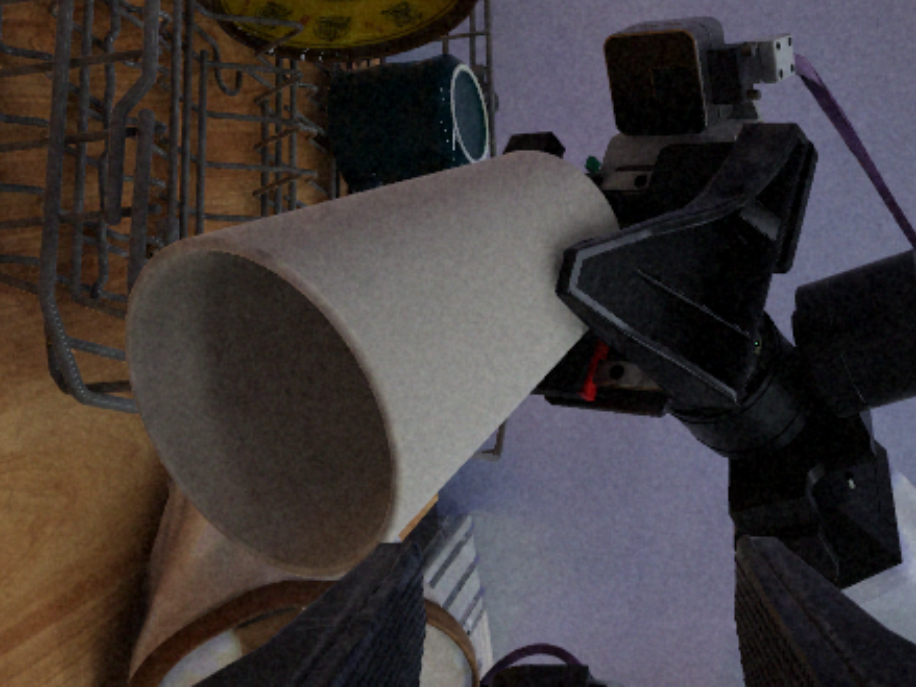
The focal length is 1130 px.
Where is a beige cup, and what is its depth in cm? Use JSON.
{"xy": [249, 385], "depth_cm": 31.1}
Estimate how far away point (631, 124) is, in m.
0.452
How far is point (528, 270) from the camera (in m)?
0.299
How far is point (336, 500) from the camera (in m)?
0.299
